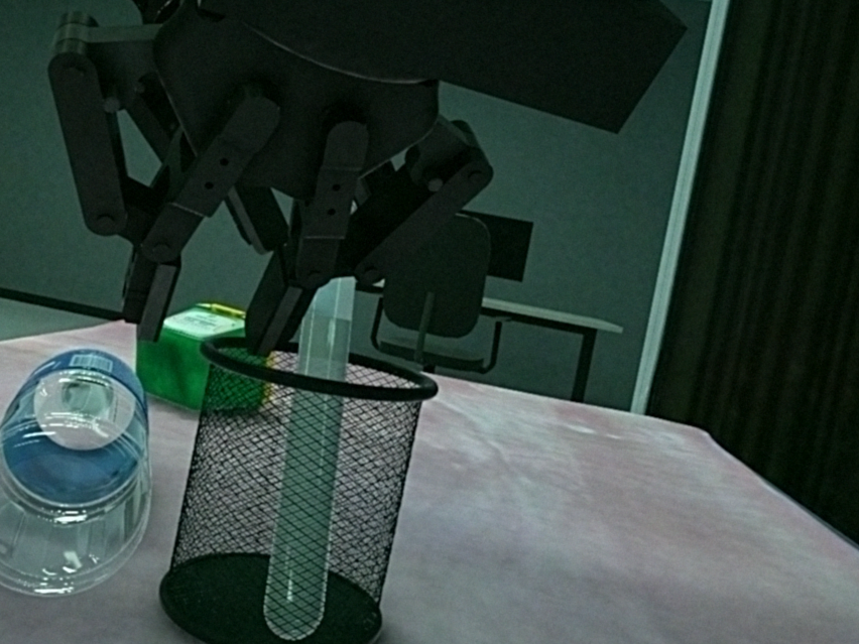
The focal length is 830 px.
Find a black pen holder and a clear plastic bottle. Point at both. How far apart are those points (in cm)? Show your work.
Black pen holder: pixel (226, 594), depth ~ 31.1 cm
Clear plastic bottle: pixel (67, 522), depth ~ 28.8 cm
Offset in the image plane ~ 6.1 cm
Depth offset = 31.1 - 28.8 = 2.3 cm
Straight-line distance = sqrt(offset in the image plane**2 + depth offset**2) = sqrt(6.1**2 + 2.3**2) = 6.5 cm
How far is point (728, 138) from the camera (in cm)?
111.3
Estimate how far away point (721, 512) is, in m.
0.59
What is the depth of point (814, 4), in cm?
107.8
